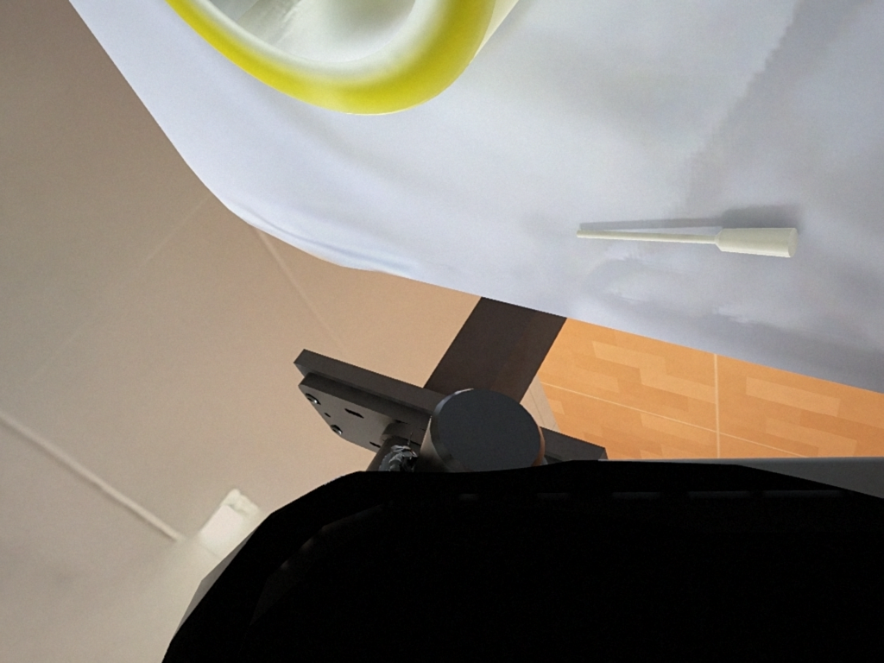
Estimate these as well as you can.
Is the cream-white rod within a radius of 6.2 centimeters around the gripper fingertips?
nope
